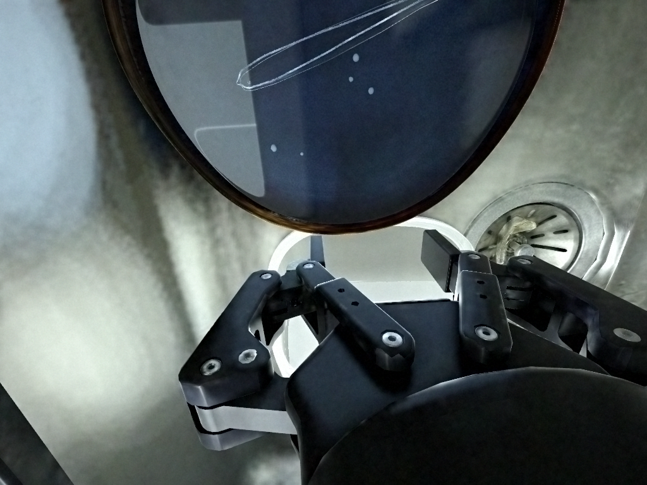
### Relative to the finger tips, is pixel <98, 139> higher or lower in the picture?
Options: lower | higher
higher

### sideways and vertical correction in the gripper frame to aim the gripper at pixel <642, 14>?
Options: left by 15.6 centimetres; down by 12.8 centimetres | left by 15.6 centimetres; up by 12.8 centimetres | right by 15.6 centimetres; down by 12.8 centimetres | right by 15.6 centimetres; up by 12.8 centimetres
right by 15.6 centimetres; up by 12.8 centimetres

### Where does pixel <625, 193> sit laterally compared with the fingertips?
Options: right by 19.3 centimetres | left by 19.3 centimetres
right by 19.3 centimetres

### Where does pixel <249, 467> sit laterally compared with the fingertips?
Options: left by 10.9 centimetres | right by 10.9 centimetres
left by 10.9 centimetres

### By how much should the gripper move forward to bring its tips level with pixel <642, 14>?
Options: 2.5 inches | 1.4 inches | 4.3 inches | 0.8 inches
1.4 inches

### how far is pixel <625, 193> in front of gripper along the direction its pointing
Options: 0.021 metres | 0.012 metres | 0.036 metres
0.036 metres

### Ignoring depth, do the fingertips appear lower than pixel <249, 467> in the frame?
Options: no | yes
no

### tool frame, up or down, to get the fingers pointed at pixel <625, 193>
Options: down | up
up

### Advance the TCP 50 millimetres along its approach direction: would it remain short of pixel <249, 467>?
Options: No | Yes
No

